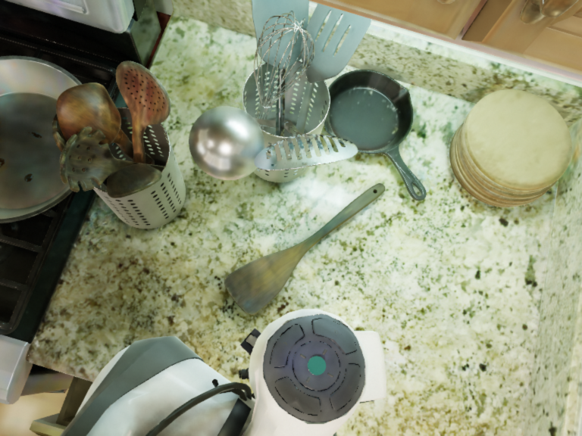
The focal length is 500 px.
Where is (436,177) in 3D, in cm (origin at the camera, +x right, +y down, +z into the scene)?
(25.0, -7.0, 85.9)

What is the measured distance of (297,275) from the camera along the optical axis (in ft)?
2.60

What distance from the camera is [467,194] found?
33.66 inches

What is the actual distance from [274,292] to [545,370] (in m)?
0.42

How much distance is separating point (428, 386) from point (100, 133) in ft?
1.94

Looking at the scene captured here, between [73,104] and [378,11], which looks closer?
[378,11]

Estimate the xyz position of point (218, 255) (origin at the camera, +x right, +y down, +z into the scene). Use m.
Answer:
(-0.115, 0.059, 0.790)

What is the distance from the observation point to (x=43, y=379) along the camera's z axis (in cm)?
86.8

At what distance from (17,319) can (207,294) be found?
27.6 cm

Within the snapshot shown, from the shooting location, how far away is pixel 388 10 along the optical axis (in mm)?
322

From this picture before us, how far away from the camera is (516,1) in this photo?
0.29 metres

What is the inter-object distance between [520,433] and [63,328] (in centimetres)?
70.5

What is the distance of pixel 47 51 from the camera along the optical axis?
83.4cm

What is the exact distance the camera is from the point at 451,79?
0.86 meters

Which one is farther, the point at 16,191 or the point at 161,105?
the point at 16,191

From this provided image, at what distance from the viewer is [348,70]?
90.1cm

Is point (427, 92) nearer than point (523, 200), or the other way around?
point (523, 200)
